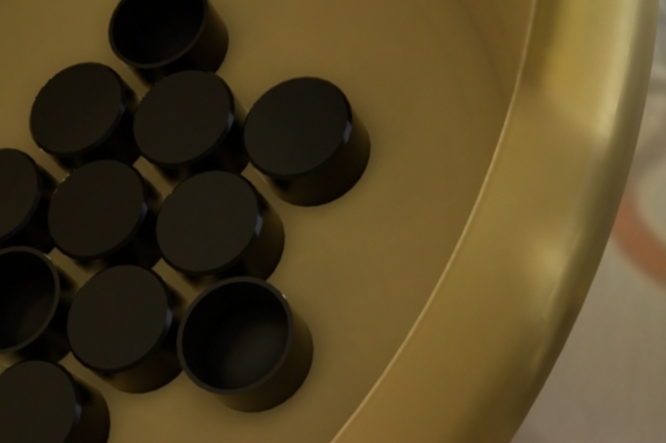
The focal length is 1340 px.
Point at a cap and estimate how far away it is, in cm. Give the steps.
Position in the image: (208, 247)
Opposite edges: (179, 275), (261, 193)
Apparent span = sqrt((261 - 179)^2 + (275 - 193)^2) = 116 px
True span: about 3.5 cm
Depth = focal length * true span / apparent span = 1340 * 3.5 / 116 = 40.4 cm
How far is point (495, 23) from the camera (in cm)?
40.5
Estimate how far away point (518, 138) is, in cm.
23.5
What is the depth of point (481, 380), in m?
0.222
